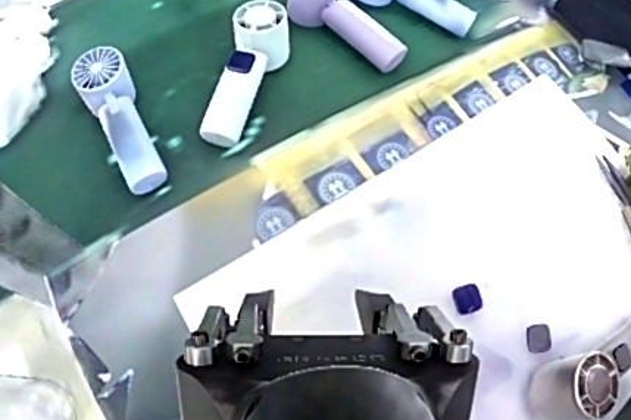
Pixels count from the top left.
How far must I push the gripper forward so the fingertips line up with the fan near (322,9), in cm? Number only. 20
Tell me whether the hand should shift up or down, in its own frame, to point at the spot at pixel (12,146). up
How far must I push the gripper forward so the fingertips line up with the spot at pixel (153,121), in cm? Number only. 17
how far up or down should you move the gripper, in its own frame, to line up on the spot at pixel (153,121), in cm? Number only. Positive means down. -12
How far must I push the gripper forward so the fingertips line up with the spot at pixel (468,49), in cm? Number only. 21
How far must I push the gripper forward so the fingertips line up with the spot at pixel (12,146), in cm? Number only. 16
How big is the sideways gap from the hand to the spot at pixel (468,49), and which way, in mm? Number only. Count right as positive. +189
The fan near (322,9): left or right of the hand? right
